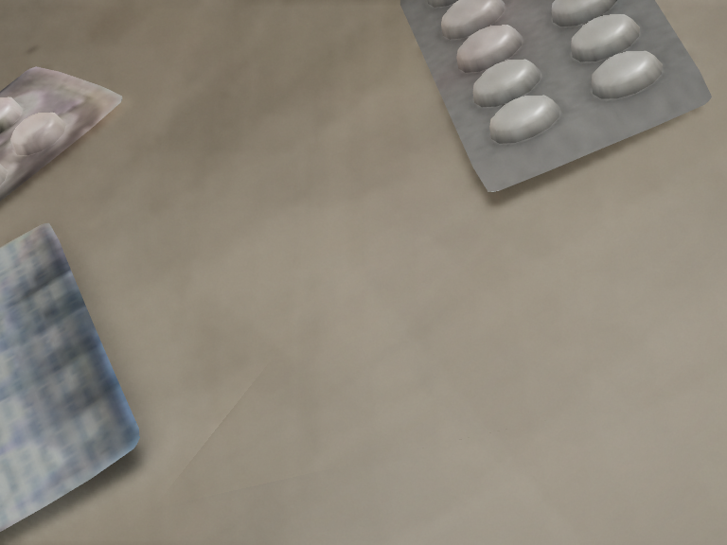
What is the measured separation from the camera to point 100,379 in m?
0.43

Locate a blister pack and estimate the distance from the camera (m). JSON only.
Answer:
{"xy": [20, 427], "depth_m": 0.430}

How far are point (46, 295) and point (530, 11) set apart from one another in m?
0.09

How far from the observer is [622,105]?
17.18 inches

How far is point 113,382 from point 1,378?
0.02 m

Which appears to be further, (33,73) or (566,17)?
(33,73)

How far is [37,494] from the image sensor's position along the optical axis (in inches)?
16.35

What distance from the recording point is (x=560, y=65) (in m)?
0.45

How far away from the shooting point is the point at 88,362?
1.425 feet

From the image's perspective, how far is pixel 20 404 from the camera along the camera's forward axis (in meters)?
0.43

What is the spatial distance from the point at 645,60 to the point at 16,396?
0.345ft

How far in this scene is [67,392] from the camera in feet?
1.41

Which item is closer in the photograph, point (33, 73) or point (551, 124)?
point (551, 124)

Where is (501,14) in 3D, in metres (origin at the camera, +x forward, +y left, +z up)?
(0.475, -0.022, 0.041)

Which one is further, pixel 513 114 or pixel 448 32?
pixel 448 32

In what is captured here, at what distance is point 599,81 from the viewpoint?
1.444 ft

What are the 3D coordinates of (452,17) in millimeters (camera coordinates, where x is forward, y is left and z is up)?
(476, -14, 41)

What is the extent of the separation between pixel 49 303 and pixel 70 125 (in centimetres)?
6.3
